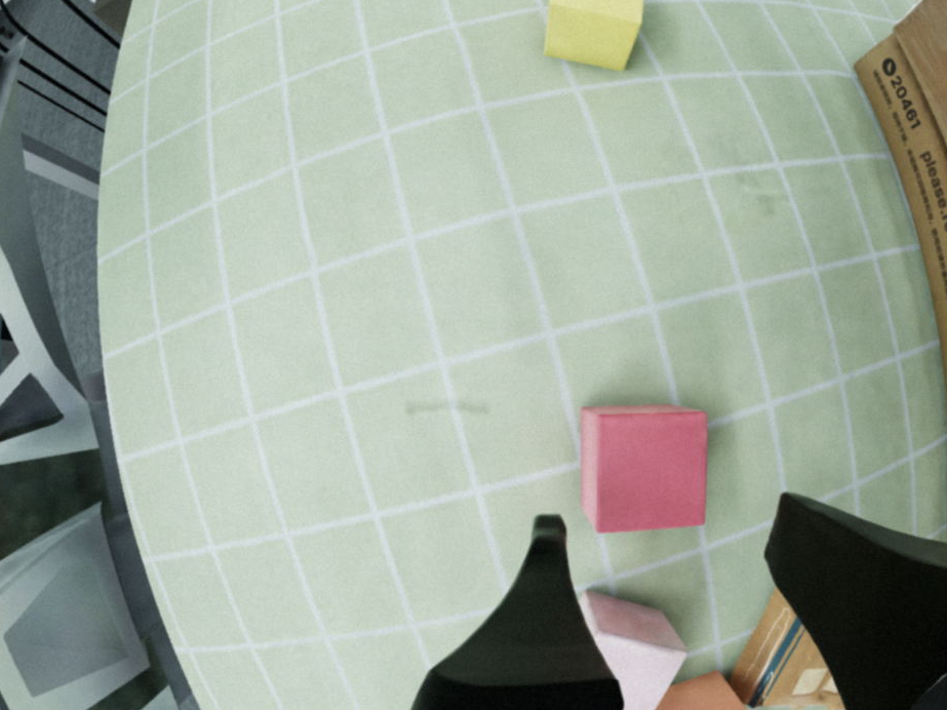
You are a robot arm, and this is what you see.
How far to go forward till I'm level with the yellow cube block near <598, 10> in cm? Looks like 6.5 cm.
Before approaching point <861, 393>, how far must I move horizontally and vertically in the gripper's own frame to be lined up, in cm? Move the gripper 11.4 cm right and 2.0 cm up.
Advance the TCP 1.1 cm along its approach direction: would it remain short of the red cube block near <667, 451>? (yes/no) yes
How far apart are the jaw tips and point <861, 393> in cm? The gap is 13.1 cm.
